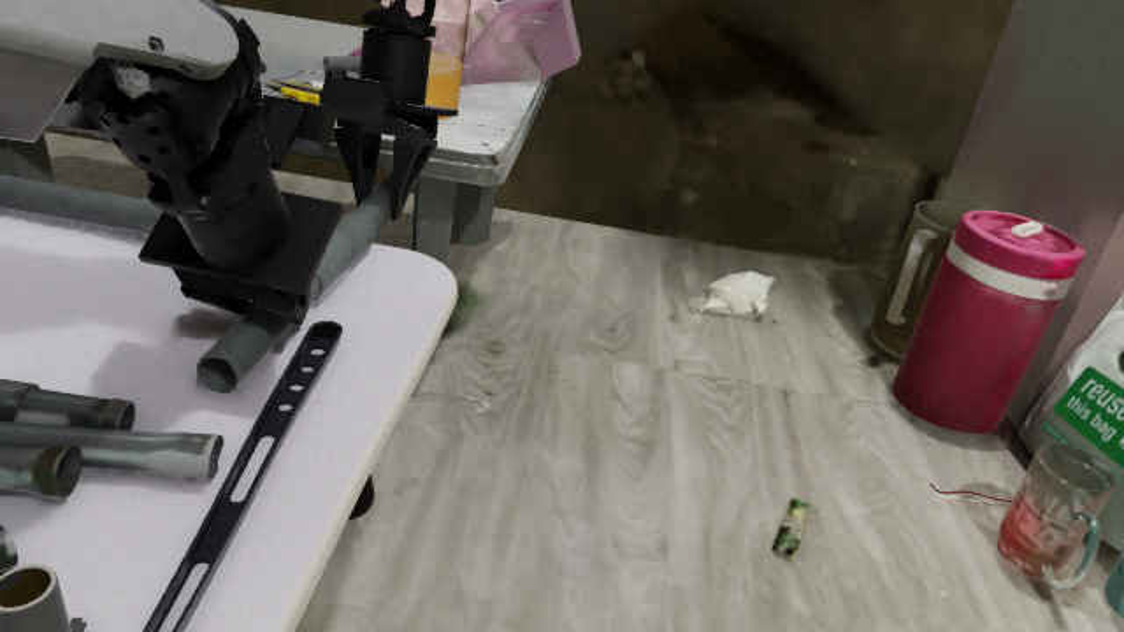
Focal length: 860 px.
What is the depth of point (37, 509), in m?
0.43
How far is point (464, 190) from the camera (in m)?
1.30
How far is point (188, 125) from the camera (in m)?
0.40
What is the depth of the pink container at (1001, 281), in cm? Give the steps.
True size ≈ 26.7 cm
Edges: (933, 424), (1030, 219)
Apparent size = √((1030 − 933)² + (424 − 219)²) = 227 px
Distance = focal length × true size ÷ apparent size = 860 × 26.7 ÷ 227 = 101.2 cm
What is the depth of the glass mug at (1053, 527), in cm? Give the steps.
True size ≈ 13.3 cm
Edges: (1029, 577), (1090, 454)
Apparent size = √((1090 − 1029)² + (577 − 454)²) = 137 px
Distance = focal length × true size ÷ apparent size = 860 × 13.3 ÷ 137 = 83.5 cm
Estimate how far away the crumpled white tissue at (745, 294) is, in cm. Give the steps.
True size ≈ 8.6 cm
Edges: (709, 285), (767, 300)
Apparent size = √((767 − 709)² + (300 − 285)²) = 60 px
Distance = focal length × true size ÷ apparent size = 860 × 8.6 ÷ 60 = 123.3 cm
